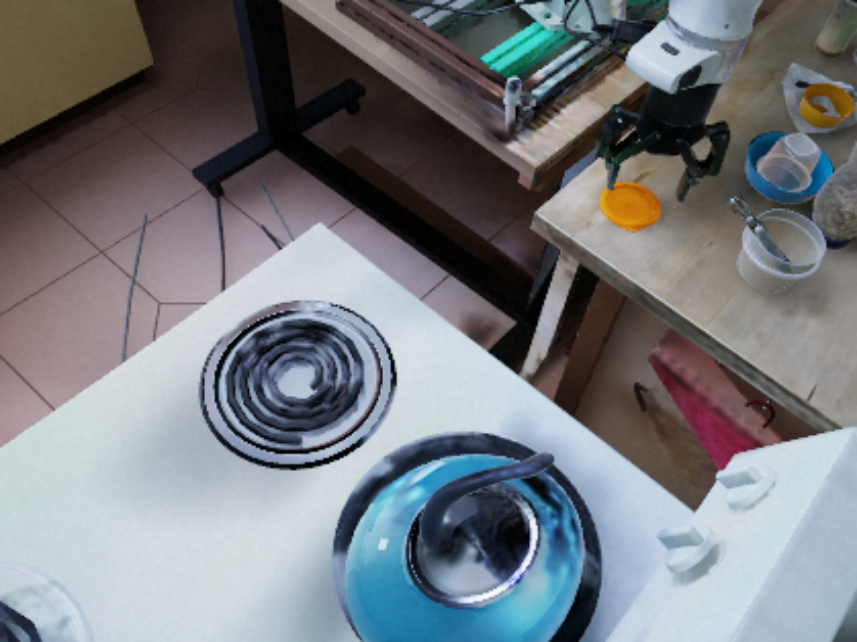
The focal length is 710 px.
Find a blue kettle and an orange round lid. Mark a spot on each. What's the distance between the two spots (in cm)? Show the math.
Blue kettle: pixel (432, 587), depth ≈ 54.3 cm
Orange round lid: pixel (616, 207), depth ≈ 92.5 cm
Difference in the image plane ≈ 43.4 cm
Depth difference = 92.5 - 54.3 = 38.2 cm
Straight-line distance = √(difference in the image plane² + depth difference²) = √(43.4² + 38.2²) = 57.8 cm
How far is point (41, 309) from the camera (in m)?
1.798
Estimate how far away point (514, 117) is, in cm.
101.9
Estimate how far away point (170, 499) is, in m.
0.684
